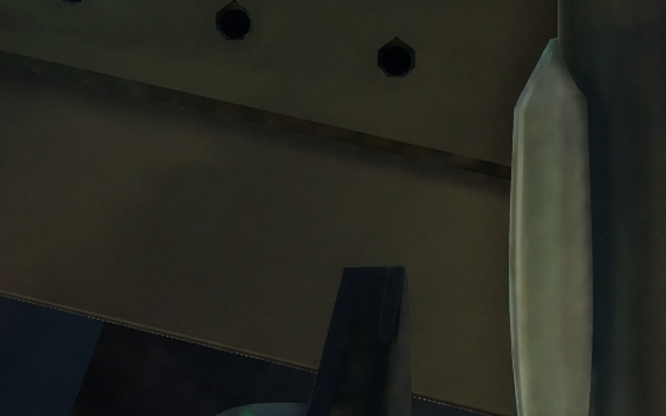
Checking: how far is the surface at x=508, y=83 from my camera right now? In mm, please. Estimated at 217 mm.
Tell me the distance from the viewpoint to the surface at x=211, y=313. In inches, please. The depth is 9.3 in.
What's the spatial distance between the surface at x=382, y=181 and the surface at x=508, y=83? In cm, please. Roughly 2.8 cm.
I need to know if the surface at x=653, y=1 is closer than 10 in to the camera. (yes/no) Yes.
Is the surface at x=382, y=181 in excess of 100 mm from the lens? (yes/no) Yes.
